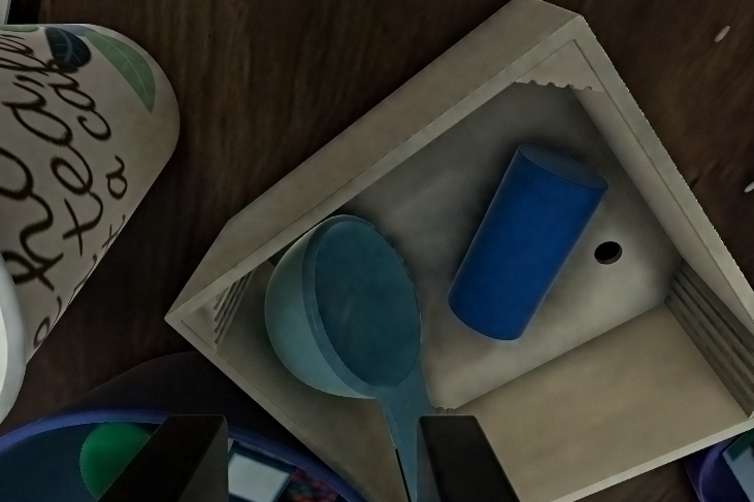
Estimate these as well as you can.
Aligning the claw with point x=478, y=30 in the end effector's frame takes 41 millimeters to the right and 86 millimeters up.
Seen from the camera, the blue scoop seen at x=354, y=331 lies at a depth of 205 millimeters.
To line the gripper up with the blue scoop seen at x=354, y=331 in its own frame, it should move 3 millimeters to the right and 17 millimeters down.
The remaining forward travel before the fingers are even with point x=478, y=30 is 102 millimeters.
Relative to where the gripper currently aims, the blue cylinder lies 58 millimeters to the right and 24 millimeters up.
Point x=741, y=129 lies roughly 184 millimeters from the fingertips.
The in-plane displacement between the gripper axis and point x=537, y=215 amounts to 59 millimeters to the right and 29 millimeters up.
